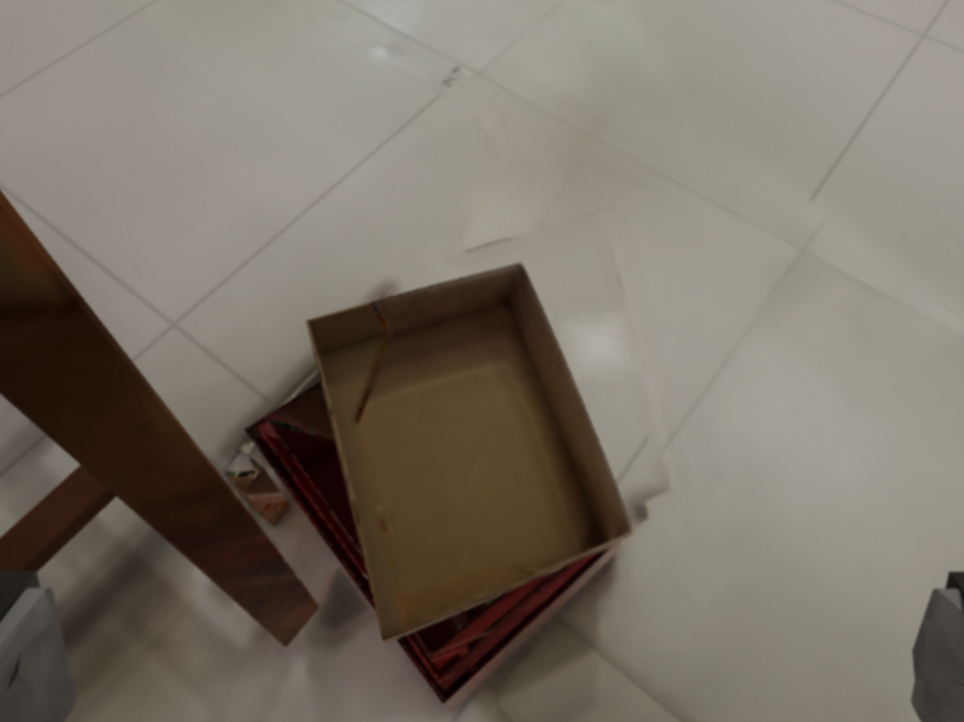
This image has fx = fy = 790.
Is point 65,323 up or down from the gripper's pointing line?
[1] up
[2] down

2

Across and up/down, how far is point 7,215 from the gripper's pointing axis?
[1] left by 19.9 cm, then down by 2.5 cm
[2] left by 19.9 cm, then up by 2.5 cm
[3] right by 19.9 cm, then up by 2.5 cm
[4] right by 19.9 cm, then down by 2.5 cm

1

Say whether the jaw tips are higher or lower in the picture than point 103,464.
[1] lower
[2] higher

1

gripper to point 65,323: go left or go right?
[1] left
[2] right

1

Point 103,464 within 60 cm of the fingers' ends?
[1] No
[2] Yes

2

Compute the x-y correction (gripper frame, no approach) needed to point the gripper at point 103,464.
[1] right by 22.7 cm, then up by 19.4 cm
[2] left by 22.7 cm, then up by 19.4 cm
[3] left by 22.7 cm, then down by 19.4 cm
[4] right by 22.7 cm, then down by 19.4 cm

3

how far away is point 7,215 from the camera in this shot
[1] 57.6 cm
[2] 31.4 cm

2

